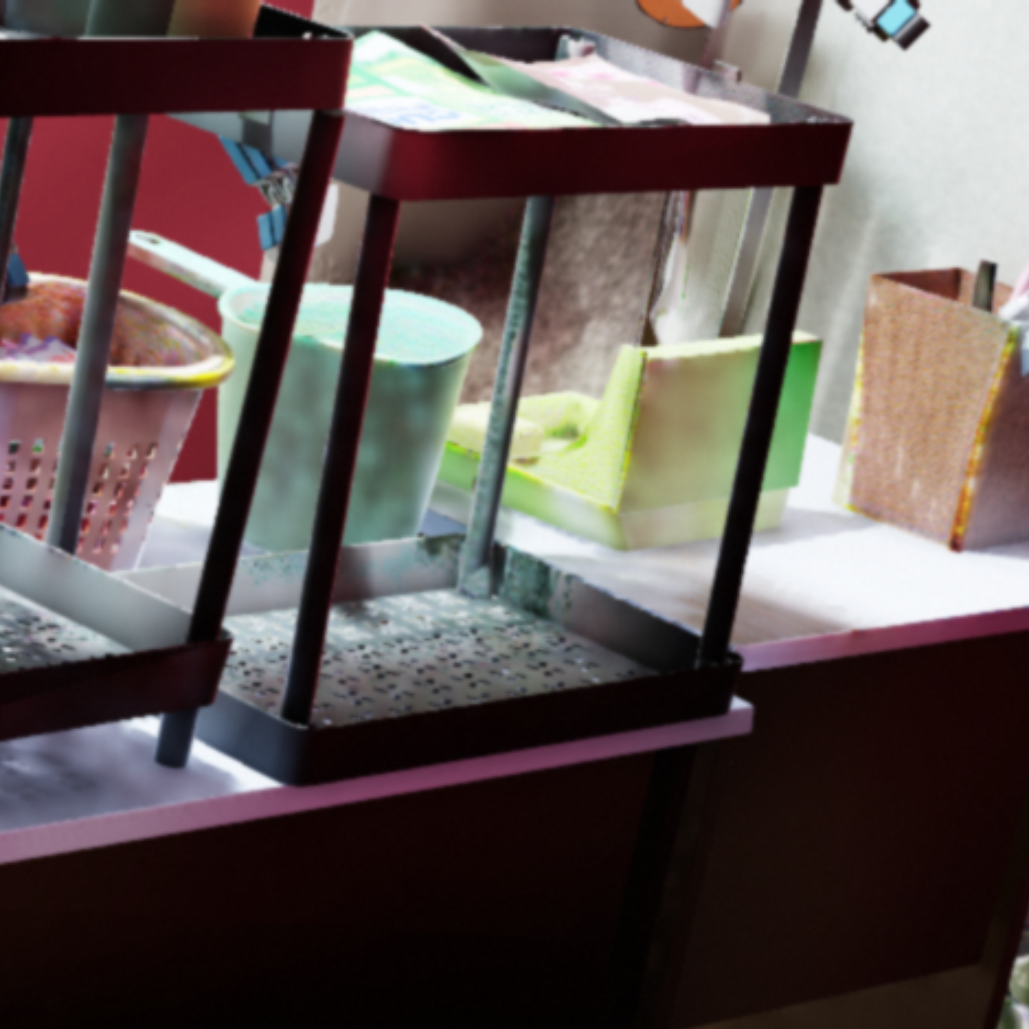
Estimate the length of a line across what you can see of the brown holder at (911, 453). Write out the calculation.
True span ~ 15.0 cm
Edges: (943, 548), (984, 311)
Span in the image = sqrt((984 - 943)**2 + (548 - 311)**2) = 241 px
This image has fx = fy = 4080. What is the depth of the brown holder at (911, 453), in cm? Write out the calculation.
Depth = focal length * true span / span in the image = 4080 * 15.0 / 241 = 253.9 cm
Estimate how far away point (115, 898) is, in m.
1.953
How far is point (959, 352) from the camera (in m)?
2.443
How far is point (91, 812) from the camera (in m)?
1.887
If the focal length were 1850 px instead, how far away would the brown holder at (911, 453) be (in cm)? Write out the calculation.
Depth = focal length * true span / span in the image = 1850 * 15.0 / 241 = 115.1 cm
